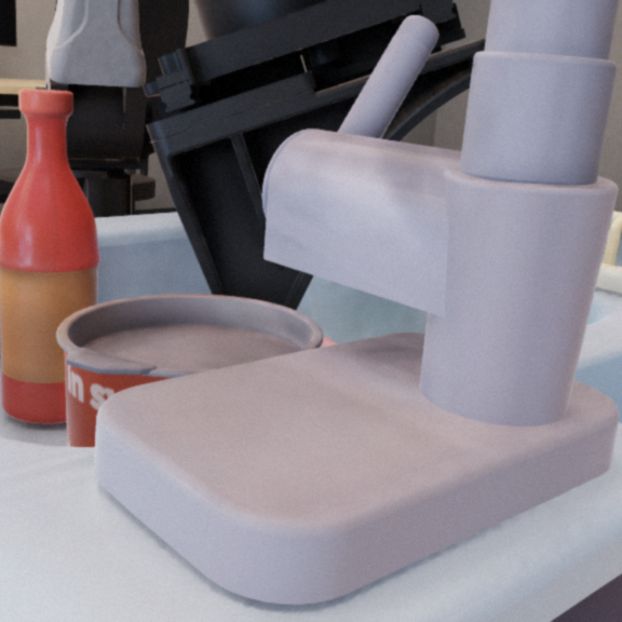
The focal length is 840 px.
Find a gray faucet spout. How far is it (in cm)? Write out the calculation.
Position in the image: (545, 59)
Endpoints: (471, 79), (612, 97)
Apparent size = √((612 − 471)² + (97 − 79)²) = 142 px
Real size ≈ 2.2 cm
Distance = focal length × real size ÷ apparent size = 840 × 2.2 ÷ 142 = 13.0 cm
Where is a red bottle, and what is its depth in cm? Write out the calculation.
Position in the image: (48, 224)
Endpoints: (48, 89), (48, 423)
Apparent size = 423 − 89 = 334 px
Real size ≈ 10.8 cm
Distance = focal length × real size ÷ apparent size = 840 × 10.8 ÷ 334 = 27.2 cm
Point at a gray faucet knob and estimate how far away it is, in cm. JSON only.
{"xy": [387, 73], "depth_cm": 17.6}
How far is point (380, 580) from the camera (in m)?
0.113
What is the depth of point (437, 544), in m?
0.119
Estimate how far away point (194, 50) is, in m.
0.242
